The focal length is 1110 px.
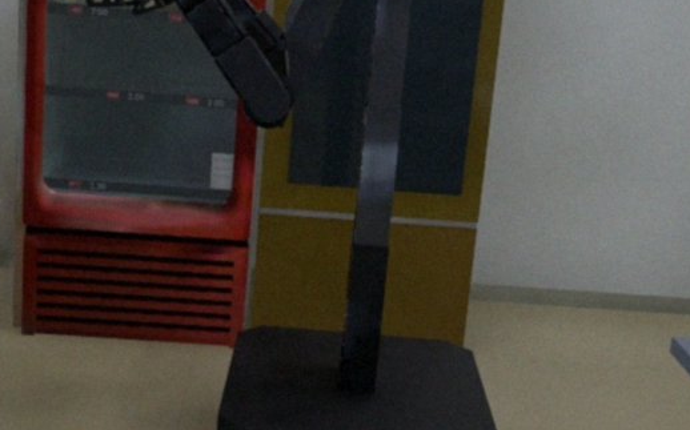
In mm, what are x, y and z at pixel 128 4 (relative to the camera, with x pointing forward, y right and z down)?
(2225, -438, -426)

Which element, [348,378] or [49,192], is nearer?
[348,378]

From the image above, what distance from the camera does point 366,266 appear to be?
2486 millimetres

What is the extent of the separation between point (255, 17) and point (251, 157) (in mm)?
649

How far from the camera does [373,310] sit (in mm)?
2513

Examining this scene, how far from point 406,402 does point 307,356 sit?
324mm

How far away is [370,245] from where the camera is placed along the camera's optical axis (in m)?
2.475

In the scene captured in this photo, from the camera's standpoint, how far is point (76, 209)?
3.253 metres

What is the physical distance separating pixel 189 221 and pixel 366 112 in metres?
1.046

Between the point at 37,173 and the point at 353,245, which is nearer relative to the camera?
the point at 353,245

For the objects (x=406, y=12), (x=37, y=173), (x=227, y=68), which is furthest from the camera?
(x=37, y=173)

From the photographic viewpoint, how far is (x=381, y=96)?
2.391 m

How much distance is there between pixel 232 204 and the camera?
10.739ft

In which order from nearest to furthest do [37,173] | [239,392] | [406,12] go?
[406,12]
[239,392]
[37,173]

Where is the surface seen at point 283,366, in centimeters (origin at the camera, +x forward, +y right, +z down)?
(266.3, -14.8, 36.3)

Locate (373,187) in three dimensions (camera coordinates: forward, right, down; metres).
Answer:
(2.441, 0.063, -0.062)

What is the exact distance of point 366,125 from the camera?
240.5cm

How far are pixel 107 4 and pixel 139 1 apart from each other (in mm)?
78

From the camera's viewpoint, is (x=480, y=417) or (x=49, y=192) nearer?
(x=480, y=417)

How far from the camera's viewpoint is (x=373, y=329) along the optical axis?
2.525 m

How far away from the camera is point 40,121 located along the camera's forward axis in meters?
3.184

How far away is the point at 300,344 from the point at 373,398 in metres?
0.342

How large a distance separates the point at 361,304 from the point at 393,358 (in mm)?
319
